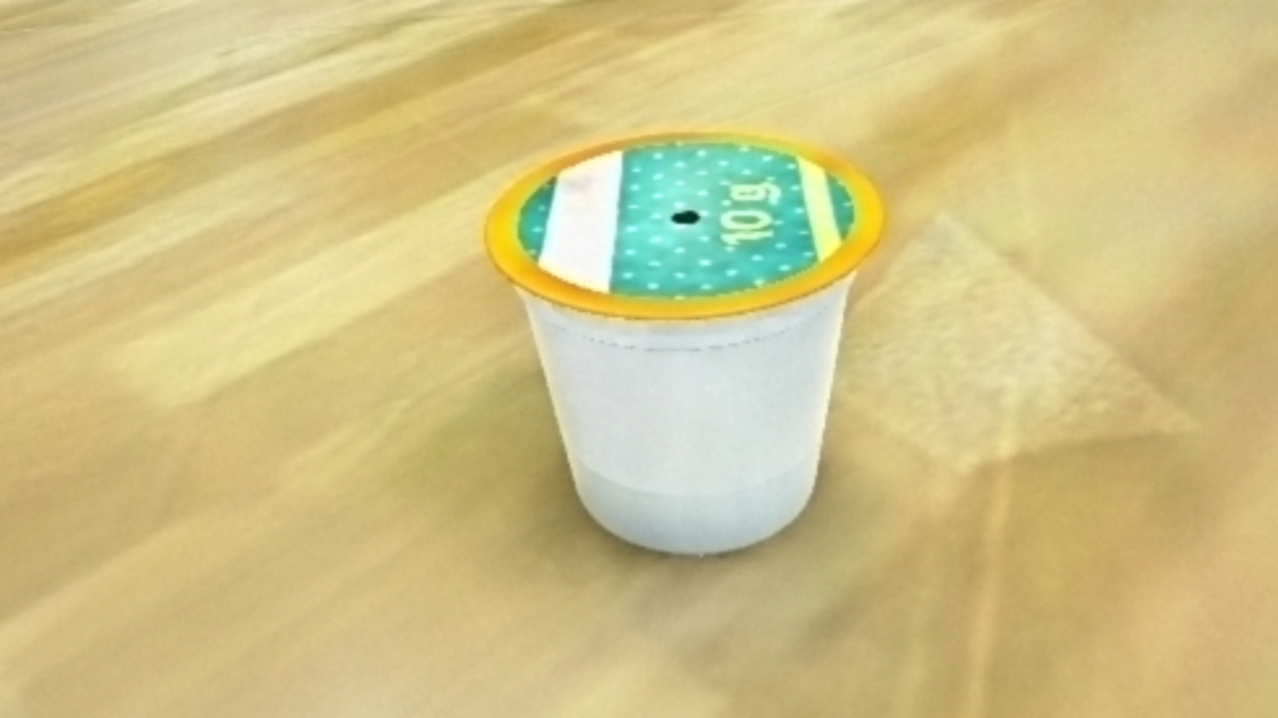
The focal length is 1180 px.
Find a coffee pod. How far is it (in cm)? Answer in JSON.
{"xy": [706, 425], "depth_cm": 14.4}
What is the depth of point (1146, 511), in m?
0.157
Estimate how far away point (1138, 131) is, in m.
0.258
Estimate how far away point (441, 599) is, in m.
0.156
